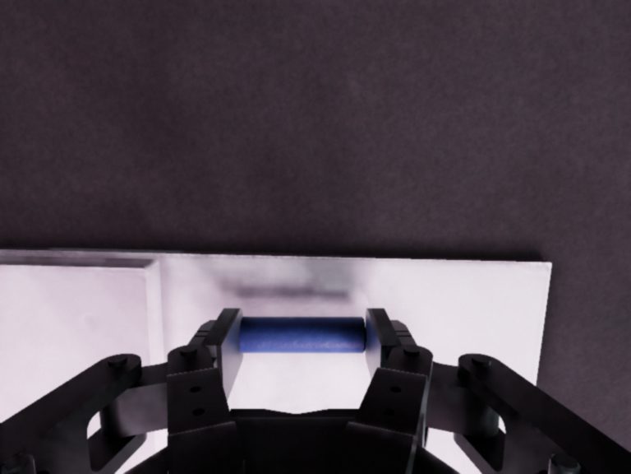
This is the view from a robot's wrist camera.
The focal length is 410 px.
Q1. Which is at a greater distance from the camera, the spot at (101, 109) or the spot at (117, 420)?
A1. spot at (101, 109)

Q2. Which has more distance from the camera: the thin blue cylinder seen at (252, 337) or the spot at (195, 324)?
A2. spot at (195, 324)

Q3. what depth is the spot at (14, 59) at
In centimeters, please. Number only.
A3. 16.9

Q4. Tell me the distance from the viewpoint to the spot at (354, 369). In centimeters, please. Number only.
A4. 18.6

